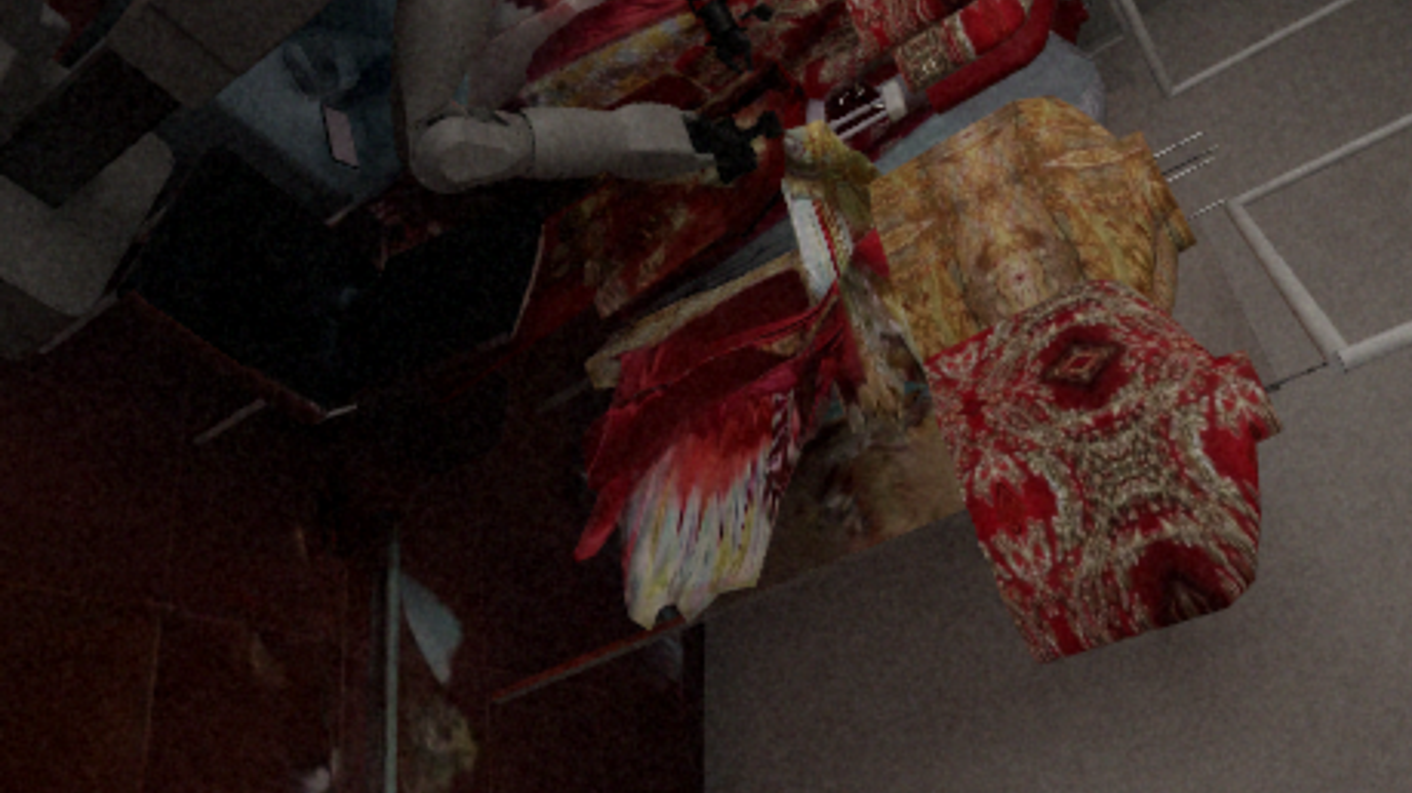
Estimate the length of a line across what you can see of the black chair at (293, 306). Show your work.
True span ≈ 62.4 cm
Endpoints: (120, 281), (513, 339)
Apparent span = √((513 − 120)² + (339 − 281)²) = 397 px
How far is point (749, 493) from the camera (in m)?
1.610
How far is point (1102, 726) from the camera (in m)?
2.561
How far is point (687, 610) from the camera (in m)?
1.582
